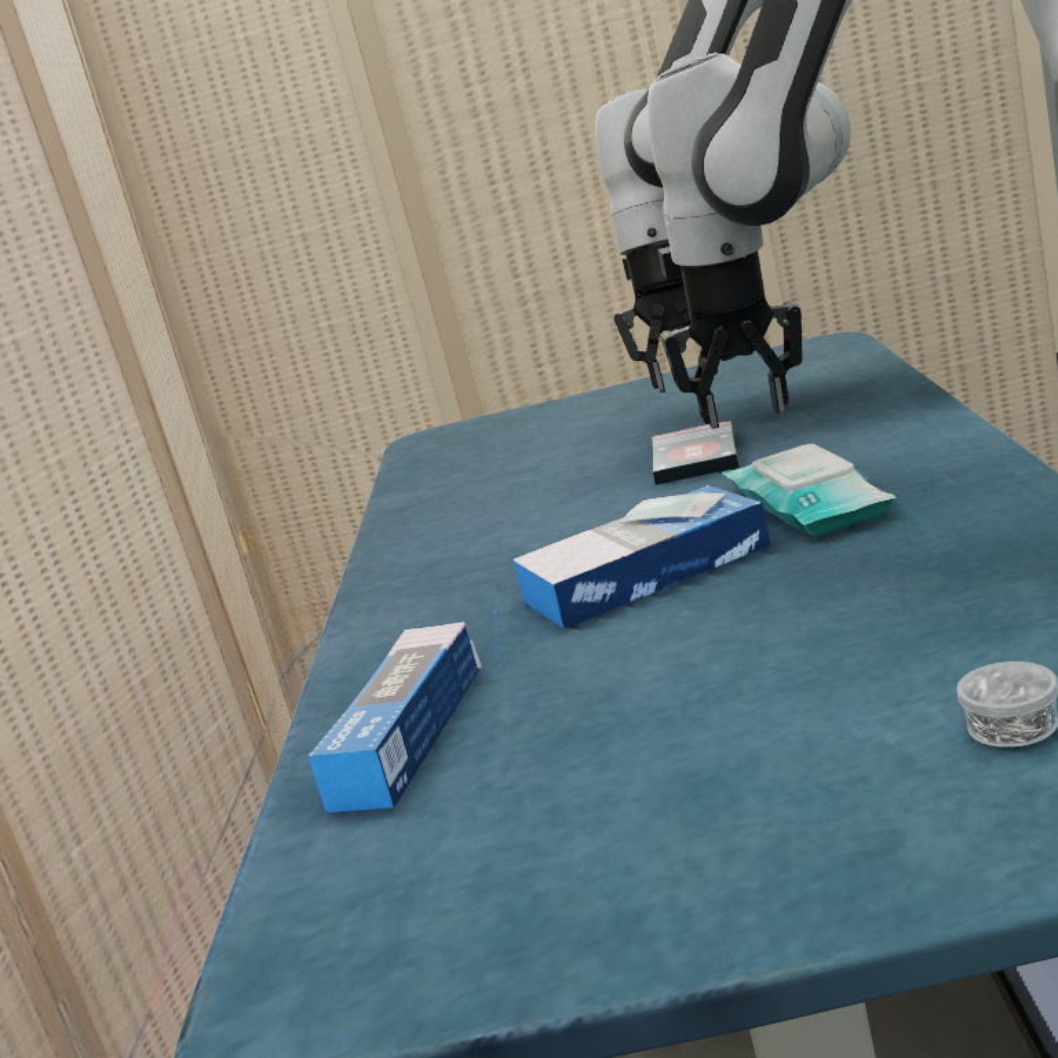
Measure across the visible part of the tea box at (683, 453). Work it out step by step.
Real size ≈ 9.4 cm
Edge pixels: (653, 460), (735, 443)
Apparent size = √((735 − 653)² + (460 − 443)²) = 84 px
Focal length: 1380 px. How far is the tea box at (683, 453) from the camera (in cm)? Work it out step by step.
Depth = focal length × real size ÷ apparent size = 1380 × 9.4 ÷ 84 = 154.4 cm
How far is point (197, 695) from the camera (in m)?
1.919
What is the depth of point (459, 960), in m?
0.776
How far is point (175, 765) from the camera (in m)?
1.867
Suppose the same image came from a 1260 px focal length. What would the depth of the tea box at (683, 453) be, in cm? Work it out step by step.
Depth = focal length × real size ÷ apparent size = 1260 × 9.4 ÷ 84 = 141.0 cm
